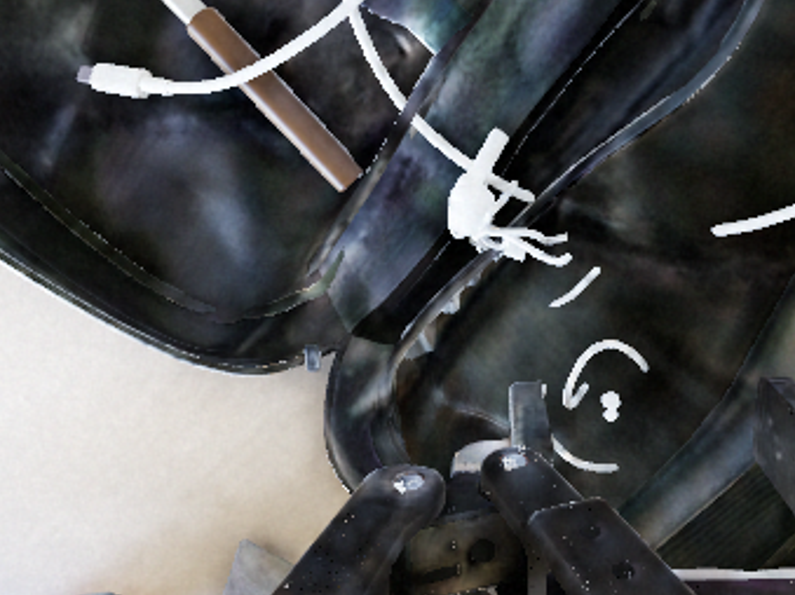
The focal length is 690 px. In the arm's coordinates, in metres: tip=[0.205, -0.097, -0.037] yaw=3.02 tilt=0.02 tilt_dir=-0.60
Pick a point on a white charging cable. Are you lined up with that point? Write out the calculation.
White charging cable: at (134, 83)
Going straight down, the gripper lands at: (627, 371)
Error right in the image ≈ -0.135 m
Error up in the image ≈ 0.084 m
Image right, in the arm's axes = (cos(yaw), sin(yaw)) = (cos(3.02), sin(3.02)) = (-0.993, 0.121)
Image up, in the arm's axes = (-sin(yaw), cos(yaw)) = (-0.121, -0.993)
Move = error right × image right + error up × image up = -0.135 × (-0.993, 0.121) + 0.084 × (-0.121, -0.993) = (0.124, -0.100) m
Goal = tip + move = (0.205, -0.097) + (0.124, -0.100) = (0.329, -0.197) m
Distance to move = √(0.124² + (-0.100)²) = 0.159 m
Lined up (within 0.02 m)? 0.159 ≥ 0.02, so no
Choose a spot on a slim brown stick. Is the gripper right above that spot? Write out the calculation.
Slim brown stick: at (336, 167)
Going straight down, the gripper lands at: (627, 371)
Error right in the image ≈ -0.081 m
Error up in the image ≈ 0.059 m
Image right, in the arm's axes = (cos(yaw), sin(yaw)) = (cos(3.02), sin(3.02)) = (-0.993, 0.121)
Image up, in the arm's axes = (-sin(yaw), cos(yaw)) = (-0.121, -0.993)
Move = error right × image right + error up × image up = -0.081 × (-0.993, 0.121) + 0.059 × (-0.121, -0.993) = (0.073, -0.068) m
Goal = tip + move = (0.205, -0.097) + (0.073, -0.068) = (0.278, -0.165) m
Distance to move = √(0.073² + (-0.068)²) = 0.100 m
Lined up (within 0.02 m)? 0.100 ≥ 0.02, so no
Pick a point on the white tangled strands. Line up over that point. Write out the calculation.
White tangled strands: at (481, 207)
Going straight down, the gripper lands at: (627, 371)
Error right in the image ≈ -0.040 m
Error up in the image ≈ 0.046 m
Image right, in the arm's axes = (cos(yaw), sin(yaw)) = (cos(3.02), sin(3.02)) = (-0.993, 0.121)
Image up, in the arm's axes = (-sin(yaw), cos(yaw)) = (-0.121, -0.993)
Move = error right × image right + error up × image up = -0.040 × (-0.993, 0.121) + 0.046 × (-0.121, -0.993) = (0.034, -0.051) m
Goal = tip + move = (0.205, -0.097) + (0.034, -0.051) = (0.239, -0.148) m
Distance to move = √(0.034² + (-0.051)²) = 0.061 m
Lined up already (within 0.02 m)? 0.061 ≥ 0.02, so no
